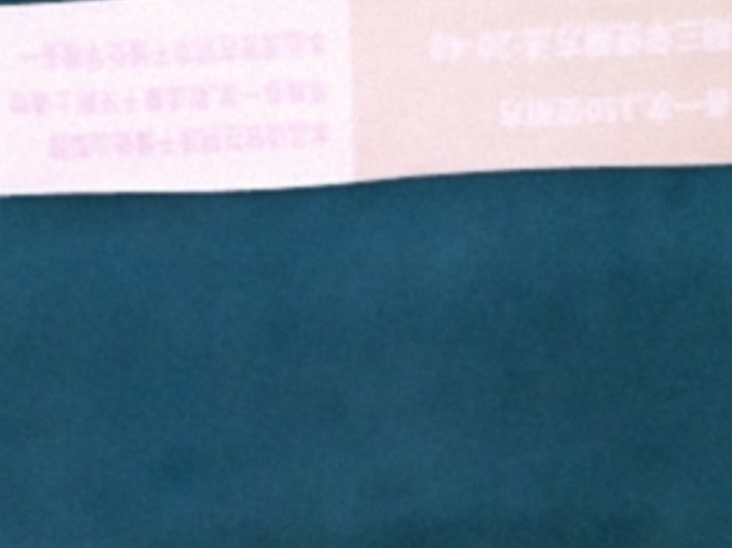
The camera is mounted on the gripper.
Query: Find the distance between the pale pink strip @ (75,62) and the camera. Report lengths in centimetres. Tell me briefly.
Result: Its depth is about 15.3 cm.
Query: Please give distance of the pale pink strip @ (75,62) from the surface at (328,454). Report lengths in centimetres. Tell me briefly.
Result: 4.5 cm or so.
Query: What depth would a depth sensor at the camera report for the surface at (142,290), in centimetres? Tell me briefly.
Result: The camera is 16.2 cm from the surface at (142,290).
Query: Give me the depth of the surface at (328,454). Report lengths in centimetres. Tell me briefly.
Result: Around 16.7 cm.
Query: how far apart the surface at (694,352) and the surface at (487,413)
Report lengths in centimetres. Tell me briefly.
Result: Best guess: 2.0 cm.
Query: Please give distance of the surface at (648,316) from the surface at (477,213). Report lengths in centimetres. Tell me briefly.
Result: Close to 1.9 cm.
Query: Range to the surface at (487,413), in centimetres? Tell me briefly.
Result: Its depth is about 16.6 cm.
